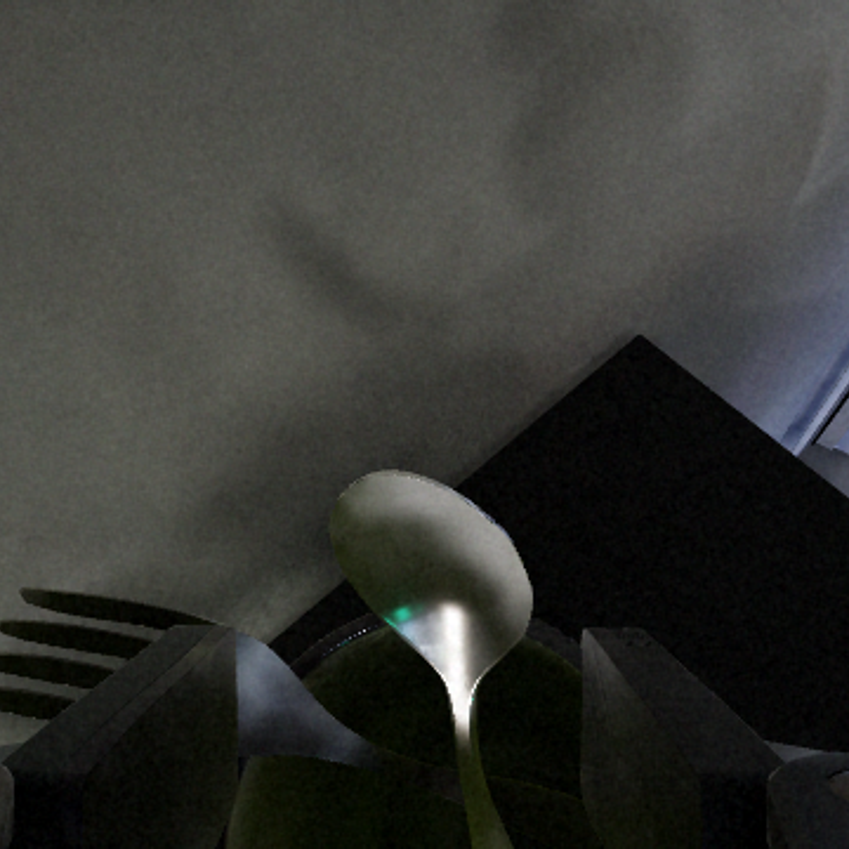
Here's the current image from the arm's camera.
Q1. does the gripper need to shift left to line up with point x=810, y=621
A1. no

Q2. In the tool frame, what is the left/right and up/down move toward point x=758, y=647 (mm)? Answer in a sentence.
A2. The in-plane displacement from the gripper axis to point x=758, y=647 amounts to 109mm right and 40mm down.

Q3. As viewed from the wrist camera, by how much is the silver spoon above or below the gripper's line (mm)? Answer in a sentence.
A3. In the gripper frame, the silver spoon's up/down displacement from the approach line is 12mm up.

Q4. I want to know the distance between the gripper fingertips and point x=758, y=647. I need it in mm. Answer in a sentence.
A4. From the fingertips, the distance to point x=758, y=647 comes to 185mm.

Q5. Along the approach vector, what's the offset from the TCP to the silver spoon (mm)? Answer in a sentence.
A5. In the gripper's forward direction, the gap from the tips to the silver spoon measures 41mm.

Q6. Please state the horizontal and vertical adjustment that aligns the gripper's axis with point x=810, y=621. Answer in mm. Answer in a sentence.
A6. Aligning the claw with point x=810, y=621 in the gripper's own frame takes 126mm right and 32mm down.

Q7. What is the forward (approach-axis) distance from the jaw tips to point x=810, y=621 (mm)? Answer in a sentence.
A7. For the fingertips to be even with point x=810, y=621, the arm must advance 145mm.

